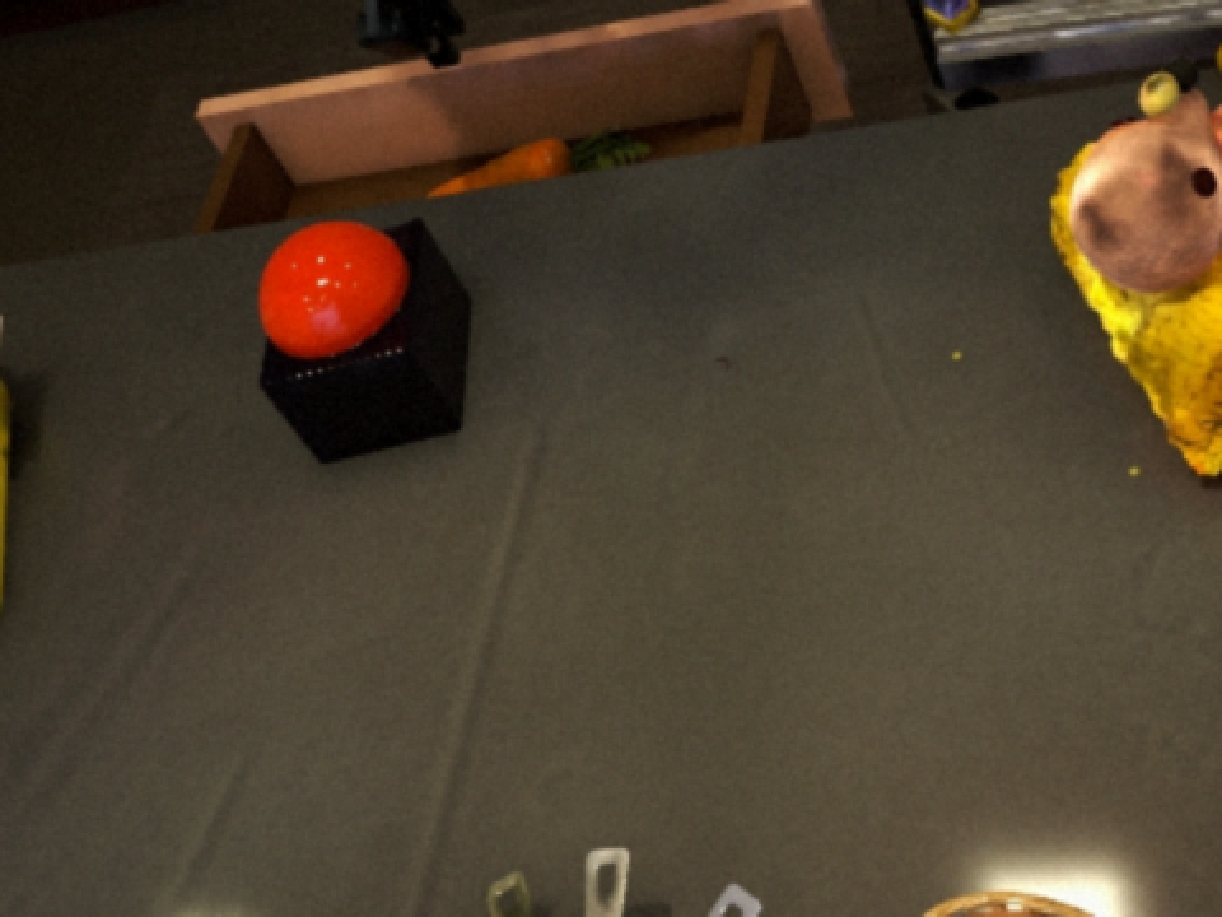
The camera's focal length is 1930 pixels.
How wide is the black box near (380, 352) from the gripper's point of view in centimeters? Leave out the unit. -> 12.2
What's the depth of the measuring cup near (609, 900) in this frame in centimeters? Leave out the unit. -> 82.7
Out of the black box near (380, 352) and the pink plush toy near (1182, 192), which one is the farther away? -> black box
